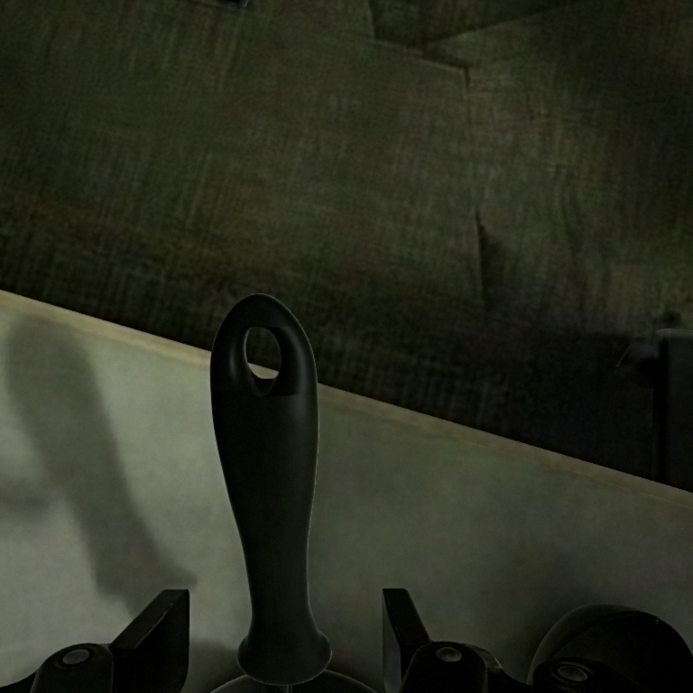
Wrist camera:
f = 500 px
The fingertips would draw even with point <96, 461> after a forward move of 4.9 inches.
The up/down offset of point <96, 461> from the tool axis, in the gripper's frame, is 1.1 inches up.
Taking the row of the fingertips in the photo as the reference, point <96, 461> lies above it.
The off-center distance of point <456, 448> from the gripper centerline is 3.0 inches to the right.
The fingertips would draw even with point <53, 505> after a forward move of 4.9 inches.
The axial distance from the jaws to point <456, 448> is 4.8 inches.
